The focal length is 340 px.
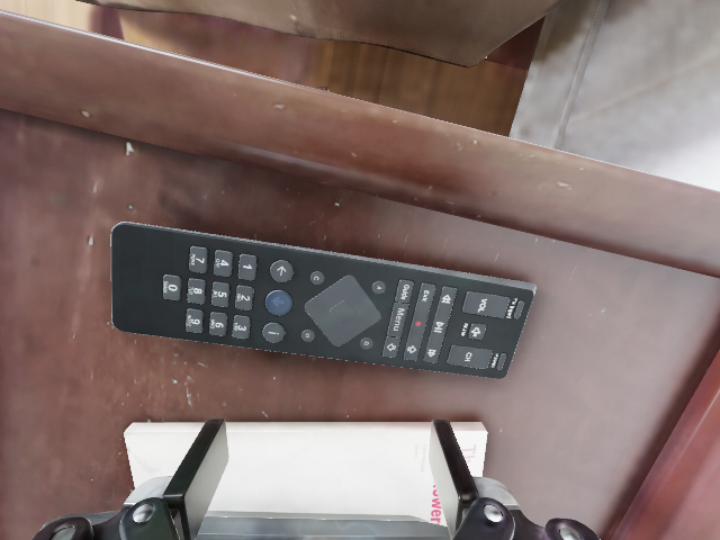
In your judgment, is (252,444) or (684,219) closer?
(684,219)

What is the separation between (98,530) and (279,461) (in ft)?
0.307

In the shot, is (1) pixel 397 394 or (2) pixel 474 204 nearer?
(2) pixel 474 204

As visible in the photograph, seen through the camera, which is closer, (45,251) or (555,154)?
(555,154)

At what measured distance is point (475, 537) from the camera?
0.092 meters

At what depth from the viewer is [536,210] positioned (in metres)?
0.137

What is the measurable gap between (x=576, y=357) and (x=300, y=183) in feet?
0.527

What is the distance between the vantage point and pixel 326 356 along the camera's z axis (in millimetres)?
149

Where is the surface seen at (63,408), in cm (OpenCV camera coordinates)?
(-15.8, 7.4, 17.6)

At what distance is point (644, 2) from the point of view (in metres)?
0.470

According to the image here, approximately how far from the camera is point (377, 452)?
0.180 meters

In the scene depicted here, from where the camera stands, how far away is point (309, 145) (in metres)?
0.126

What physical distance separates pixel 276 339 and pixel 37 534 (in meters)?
0.085

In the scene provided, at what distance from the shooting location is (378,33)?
0.624 m

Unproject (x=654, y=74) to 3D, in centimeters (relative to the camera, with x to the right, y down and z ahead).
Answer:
(35.5, -23.7, 43.0)

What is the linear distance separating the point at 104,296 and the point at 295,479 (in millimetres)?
135

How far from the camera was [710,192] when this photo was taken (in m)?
0.129
